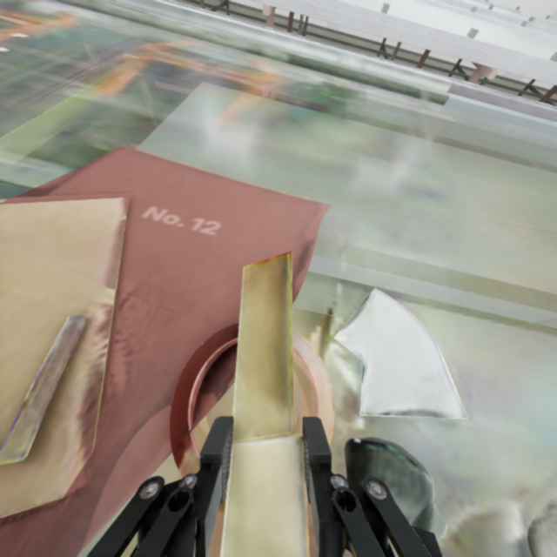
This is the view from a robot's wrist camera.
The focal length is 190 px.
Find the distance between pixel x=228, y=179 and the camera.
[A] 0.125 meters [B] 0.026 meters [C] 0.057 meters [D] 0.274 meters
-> D
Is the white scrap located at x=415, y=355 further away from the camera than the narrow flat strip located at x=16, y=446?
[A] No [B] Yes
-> B
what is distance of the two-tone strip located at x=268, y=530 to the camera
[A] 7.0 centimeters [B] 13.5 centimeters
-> A
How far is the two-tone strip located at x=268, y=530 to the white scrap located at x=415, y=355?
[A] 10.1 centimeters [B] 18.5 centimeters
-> B
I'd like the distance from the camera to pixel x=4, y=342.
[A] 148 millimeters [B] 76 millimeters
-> A
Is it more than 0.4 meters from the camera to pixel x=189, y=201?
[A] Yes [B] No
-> B
